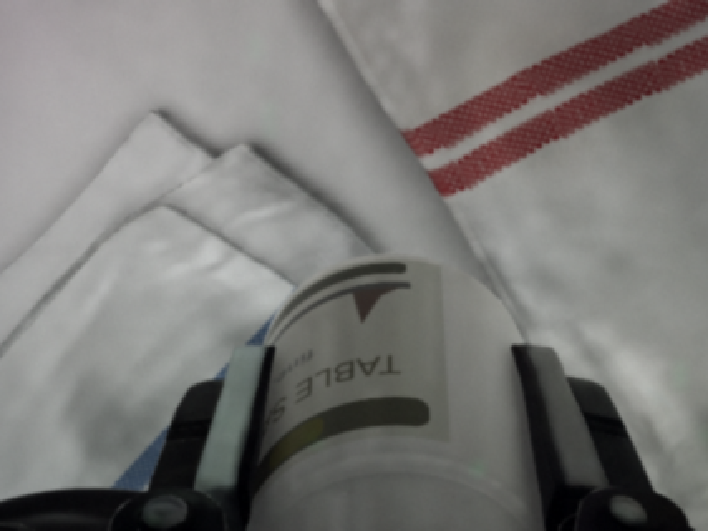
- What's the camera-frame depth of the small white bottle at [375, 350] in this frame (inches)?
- 4.9 inches.
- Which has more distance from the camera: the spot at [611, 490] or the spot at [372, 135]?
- The spot at [372, 135].
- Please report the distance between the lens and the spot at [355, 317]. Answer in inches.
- 5.3 inches.
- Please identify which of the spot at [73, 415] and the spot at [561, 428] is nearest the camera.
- The spot at [561, 428].
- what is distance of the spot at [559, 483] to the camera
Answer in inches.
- 4.3 inches.
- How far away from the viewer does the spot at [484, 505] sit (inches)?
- 4.1 inches.
